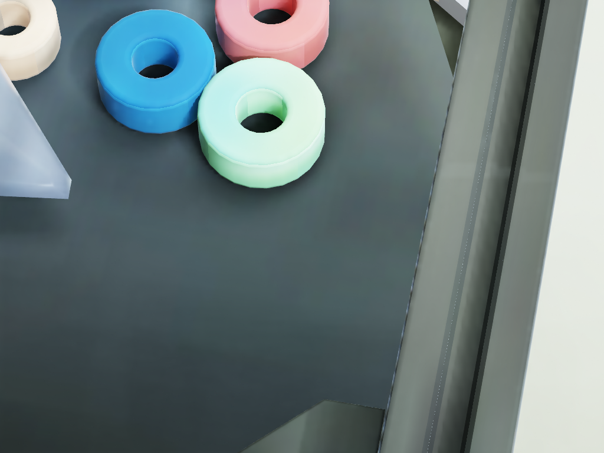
(1) Which one is closer to the lens, the point at 334,438 or the blue toy ring at pixel 188,54, in this image?
A) the point at 334,438
B) the blue toy ring at pixel 188,54
Solution: A
(2) Could you work out the distance between the pale green toy ring at pixel 219,117 and the blue toy ring at pixel 188,54?
A) 24 millimetres
B) 49 millimetres
C) 11 millimetres
D) 101 millimetres
Solution: A
(3) Let me know the depth of the pale green toy ring at pixel 219,117.
A) 589 millimetres
B) 1222 millimetres
Solution: A
(4) Depth to the point at 245,62, please.
A) 1078 millimetres
B) 598 millimetres
C) 332 millimetres
Solution: B
(5) closest to cam between the point at 287,46 and the point at 248,449?
A) the point at 248,449
B) the point at 287,46
Solution: A
(6) Distance of the point at 478,149 from the lens?
A) 602 millimetres
B) 327 millimetres
C) 1108 millimetres
Solution: B
(7) For the log: distance between the point at 287,46 and the point at 248,449?
A) 296 millimetres
B) 138 millimetres
C) 202 millimetres
Solution: A
(8) depth of the point at 137,75
A) 307 millimetres
B) 596 millimetres
Solution: B
